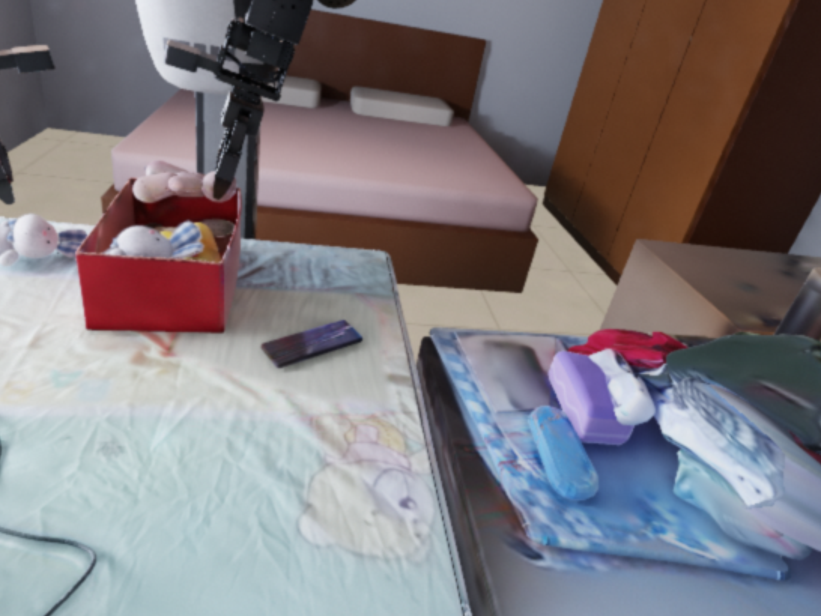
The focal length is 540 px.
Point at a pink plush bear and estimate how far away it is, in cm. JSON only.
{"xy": [146, 191], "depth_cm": 86.7}
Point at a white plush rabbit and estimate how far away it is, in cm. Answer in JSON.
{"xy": [3, 250], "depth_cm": 86.2}
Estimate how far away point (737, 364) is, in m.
0.668
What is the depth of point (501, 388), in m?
0.819
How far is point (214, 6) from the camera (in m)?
0.978
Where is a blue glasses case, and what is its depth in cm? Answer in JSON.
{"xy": [557, 454], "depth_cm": 68.7}
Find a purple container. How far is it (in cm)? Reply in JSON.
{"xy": [564, 376], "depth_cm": 79.2}
